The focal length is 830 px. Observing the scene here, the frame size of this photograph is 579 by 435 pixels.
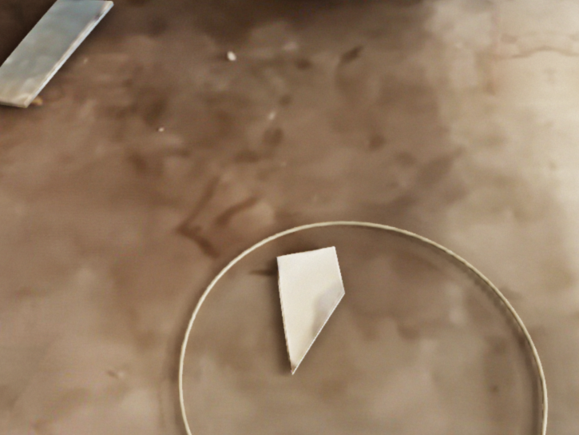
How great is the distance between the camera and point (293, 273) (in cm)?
32.7

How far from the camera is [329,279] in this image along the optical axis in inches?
12.77

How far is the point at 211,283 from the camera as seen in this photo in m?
0.33

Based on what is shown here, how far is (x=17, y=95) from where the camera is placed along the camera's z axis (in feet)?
1.28

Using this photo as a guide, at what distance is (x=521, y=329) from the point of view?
0.31 meters

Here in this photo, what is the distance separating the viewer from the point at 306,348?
1.017 ft

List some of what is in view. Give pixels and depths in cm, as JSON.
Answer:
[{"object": "pale grey rectangular slab", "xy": [27, 61], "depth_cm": 40.4}, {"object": "thin curved wire", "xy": [544, 425], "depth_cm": 29.0}, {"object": "small cream scrap", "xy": [318, 297], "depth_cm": 32.0}]

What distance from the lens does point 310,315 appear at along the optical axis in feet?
1.04
